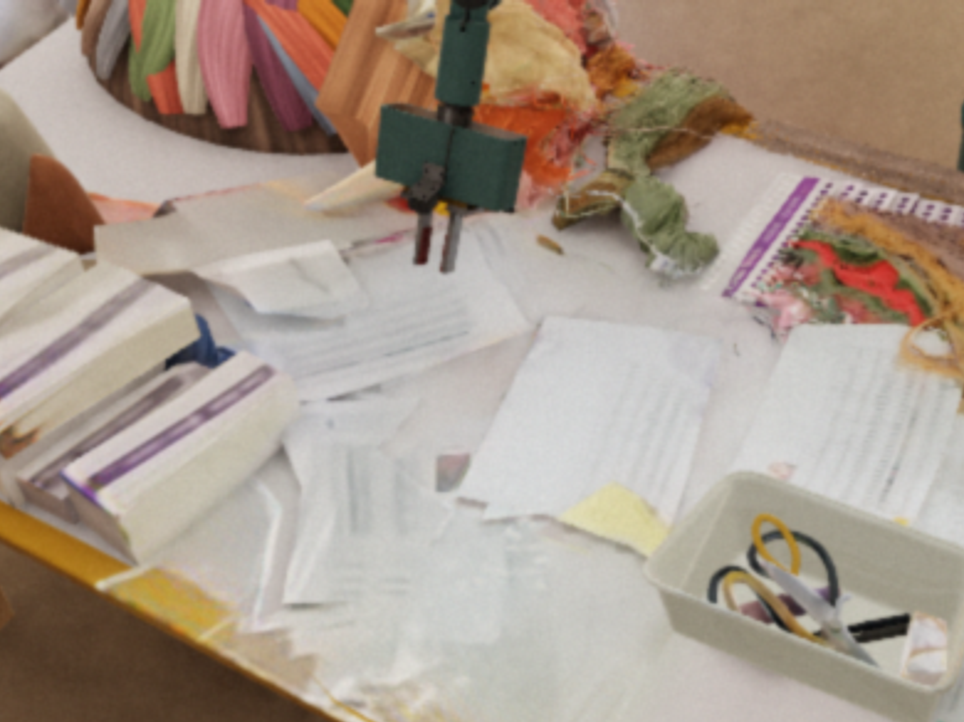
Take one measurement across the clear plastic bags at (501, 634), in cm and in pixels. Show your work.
Physical span ≈ 26.0 cm
Edges: (341, 703), (588, 598)
Span in the image = √((588 - 341)² + (703 - 598)²) = 268 px
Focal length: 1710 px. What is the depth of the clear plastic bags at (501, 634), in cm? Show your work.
Depth = focal length × physical span / span in the image = 1710 × 26.0 / 268 = 165.9 cm
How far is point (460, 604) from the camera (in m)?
1.688
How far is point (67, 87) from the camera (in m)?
2.346
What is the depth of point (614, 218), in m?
2.078
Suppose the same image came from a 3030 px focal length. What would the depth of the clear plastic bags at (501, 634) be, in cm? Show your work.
Depth = focal length × physical span / span in the image = 3030 × 26.0 / 268 = 294.0 cm
